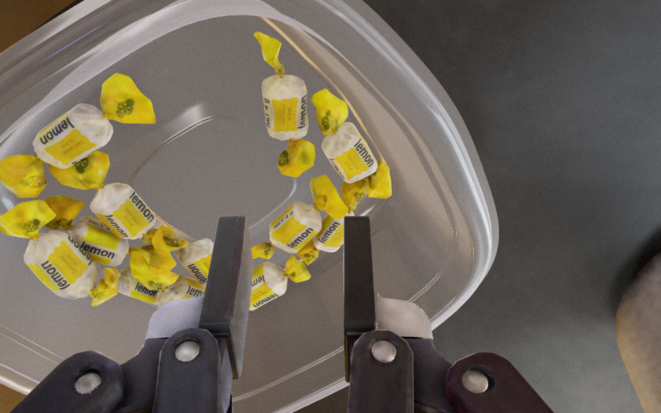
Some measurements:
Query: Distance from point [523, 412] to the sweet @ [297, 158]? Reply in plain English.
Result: That's roughly 5.1 inches.
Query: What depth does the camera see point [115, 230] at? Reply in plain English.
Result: 8.1 inches, roughly.
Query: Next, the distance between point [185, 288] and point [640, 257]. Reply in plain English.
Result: It's about 10.2 inches.
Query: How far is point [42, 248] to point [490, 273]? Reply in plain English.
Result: Looks like 8.6 inches.
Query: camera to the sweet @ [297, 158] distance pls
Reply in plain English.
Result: I'd say 8.1 inches.
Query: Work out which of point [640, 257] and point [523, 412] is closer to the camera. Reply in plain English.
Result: It looks like point [523, 412] is nearer.
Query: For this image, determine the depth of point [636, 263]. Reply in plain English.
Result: That's 12.7 inches.
